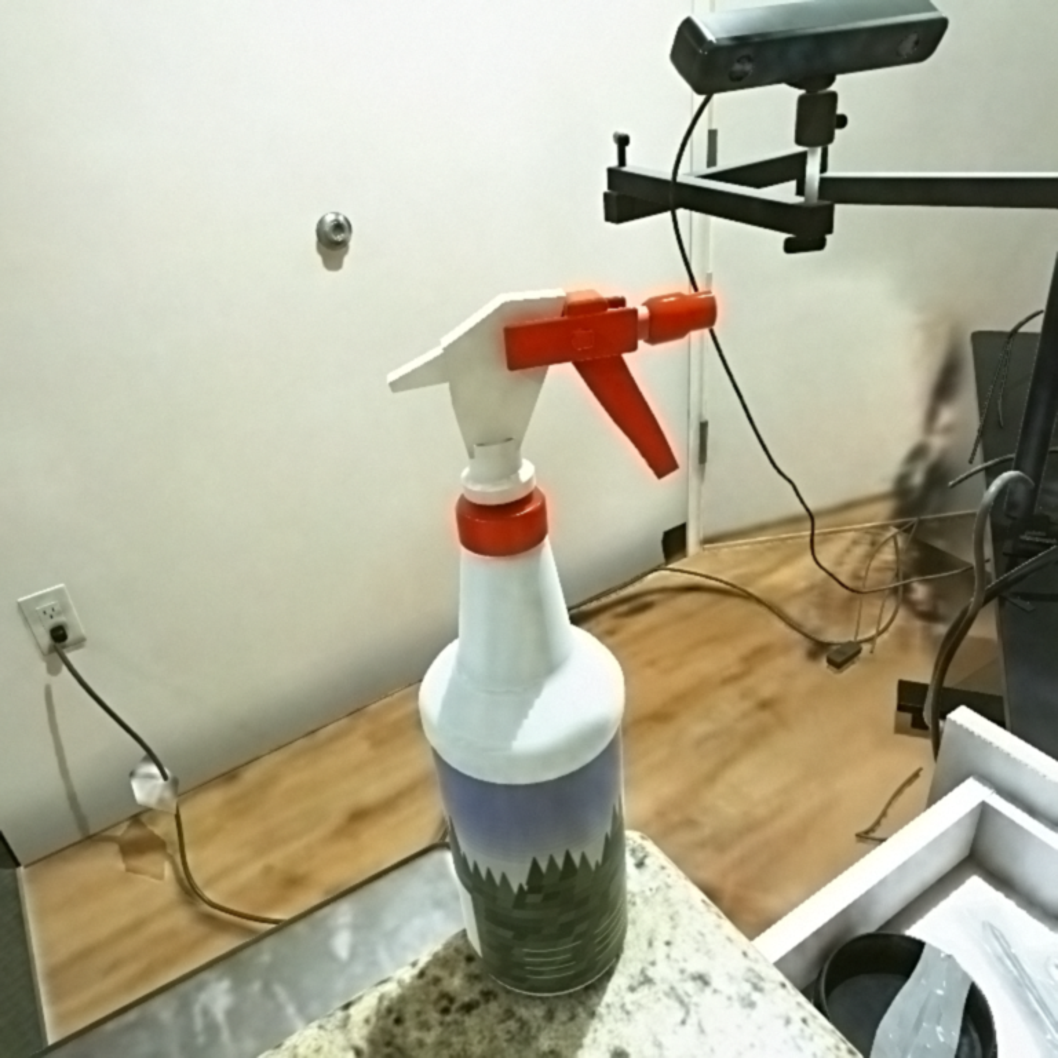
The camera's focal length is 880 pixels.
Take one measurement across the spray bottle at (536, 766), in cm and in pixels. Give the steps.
Actual span ≈ 7.7 cm
Opposite edges: (436, 778), (622, 757)
Apparent span = √((622 − 436)² + (778 − 757)²) = 187 px
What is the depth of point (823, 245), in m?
0.569
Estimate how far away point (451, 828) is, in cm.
37.7
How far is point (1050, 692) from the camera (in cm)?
71.0
